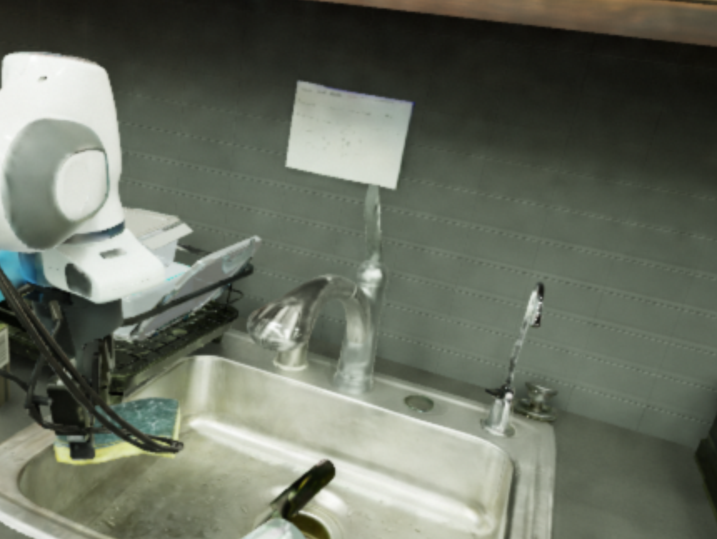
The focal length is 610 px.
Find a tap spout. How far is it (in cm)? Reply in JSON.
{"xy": [267, 327], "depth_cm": 59.0}
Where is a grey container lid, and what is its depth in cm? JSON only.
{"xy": [189, 281], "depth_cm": 73.3}
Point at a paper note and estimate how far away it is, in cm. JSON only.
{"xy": [335, 130], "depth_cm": 90.6}
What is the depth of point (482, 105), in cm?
82.9
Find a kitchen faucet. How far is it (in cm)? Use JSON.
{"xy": [374, 251], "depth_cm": 80.2}
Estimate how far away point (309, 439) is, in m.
0.884
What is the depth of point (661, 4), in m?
0.521
